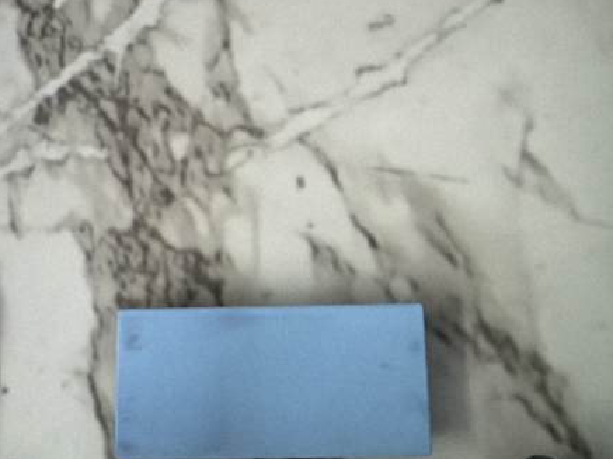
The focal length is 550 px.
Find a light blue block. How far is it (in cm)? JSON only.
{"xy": [341, 399], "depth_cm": 10.5}
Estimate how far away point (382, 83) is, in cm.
13.0
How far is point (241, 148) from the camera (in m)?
0.128
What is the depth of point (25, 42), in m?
0.134
